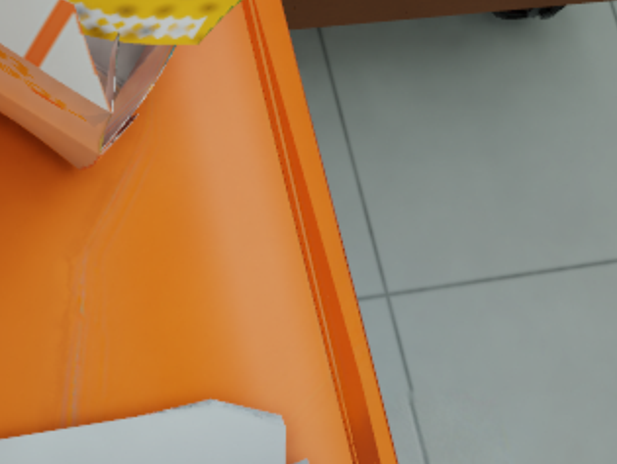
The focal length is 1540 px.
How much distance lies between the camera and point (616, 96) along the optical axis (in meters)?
1.932

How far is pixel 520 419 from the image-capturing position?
1.750m

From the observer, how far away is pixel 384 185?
5.867 ft

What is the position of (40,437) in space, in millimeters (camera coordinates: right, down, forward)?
(-121, 93, 688)

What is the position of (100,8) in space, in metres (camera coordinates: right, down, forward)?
(-0.086, -0.092, 0.628)

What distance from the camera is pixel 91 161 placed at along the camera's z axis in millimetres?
710

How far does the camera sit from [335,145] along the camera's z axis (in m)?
1.784

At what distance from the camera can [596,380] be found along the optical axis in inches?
70.75

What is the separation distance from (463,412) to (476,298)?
13.5cm

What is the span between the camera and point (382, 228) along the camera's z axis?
5.806ft

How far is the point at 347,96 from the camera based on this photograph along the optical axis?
1809 millimetres

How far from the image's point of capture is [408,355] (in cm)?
173.0

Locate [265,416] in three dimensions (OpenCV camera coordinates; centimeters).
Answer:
(-2.1, 8.7, 72.9)
